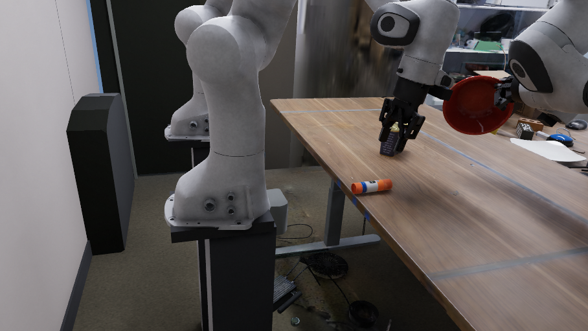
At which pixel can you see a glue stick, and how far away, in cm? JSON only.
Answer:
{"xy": [379, 185], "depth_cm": 96.6}

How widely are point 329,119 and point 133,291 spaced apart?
1.223 metres

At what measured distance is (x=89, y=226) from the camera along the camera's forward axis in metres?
1.953

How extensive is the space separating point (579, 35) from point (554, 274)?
0.416m

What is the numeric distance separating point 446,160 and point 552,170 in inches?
12.07

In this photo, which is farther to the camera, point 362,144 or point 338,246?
point 338,246

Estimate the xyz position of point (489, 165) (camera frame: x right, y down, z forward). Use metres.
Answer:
(0.593, 0.000, 1.185)

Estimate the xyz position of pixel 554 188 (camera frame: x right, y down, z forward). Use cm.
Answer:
(70.4, 6.1, 106.1)

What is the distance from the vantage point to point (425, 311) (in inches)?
71.21

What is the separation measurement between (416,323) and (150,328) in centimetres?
116.4

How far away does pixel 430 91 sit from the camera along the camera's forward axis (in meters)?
0.921

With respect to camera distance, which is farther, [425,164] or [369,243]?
[369,243]

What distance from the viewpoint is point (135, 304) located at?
1727 millimetres

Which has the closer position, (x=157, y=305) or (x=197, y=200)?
(x=197, y=200)

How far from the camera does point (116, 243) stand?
2035 millimetres

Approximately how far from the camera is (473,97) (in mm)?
1039

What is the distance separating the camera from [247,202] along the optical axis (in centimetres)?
75.9

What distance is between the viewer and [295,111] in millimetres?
1615
